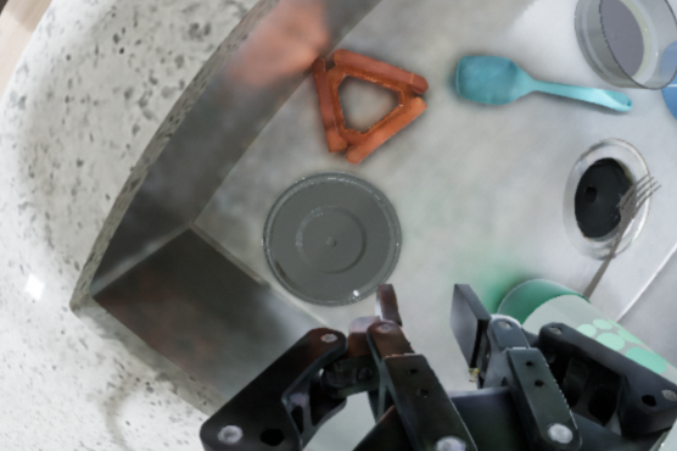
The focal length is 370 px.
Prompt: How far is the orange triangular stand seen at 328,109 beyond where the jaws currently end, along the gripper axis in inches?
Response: 4 inches

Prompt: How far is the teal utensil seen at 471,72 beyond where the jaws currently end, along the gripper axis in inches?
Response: 5 inches

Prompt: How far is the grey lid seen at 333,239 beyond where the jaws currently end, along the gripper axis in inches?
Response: 5 inches

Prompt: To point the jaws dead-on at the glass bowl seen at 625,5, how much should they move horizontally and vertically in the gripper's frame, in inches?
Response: Right 8 inches and up 8 inches

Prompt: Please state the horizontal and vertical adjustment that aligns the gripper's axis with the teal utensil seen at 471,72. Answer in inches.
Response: Right 2 inches and up 5 inches

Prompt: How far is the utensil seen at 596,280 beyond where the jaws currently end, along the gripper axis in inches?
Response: 5 inches

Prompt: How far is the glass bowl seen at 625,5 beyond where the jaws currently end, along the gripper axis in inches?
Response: 5 inches

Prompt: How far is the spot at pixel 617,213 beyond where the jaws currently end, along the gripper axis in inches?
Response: 6 inches

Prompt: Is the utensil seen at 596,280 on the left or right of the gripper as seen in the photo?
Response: Right

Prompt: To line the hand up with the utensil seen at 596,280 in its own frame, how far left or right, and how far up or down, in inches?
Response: Right 8 inches and down 2 inches

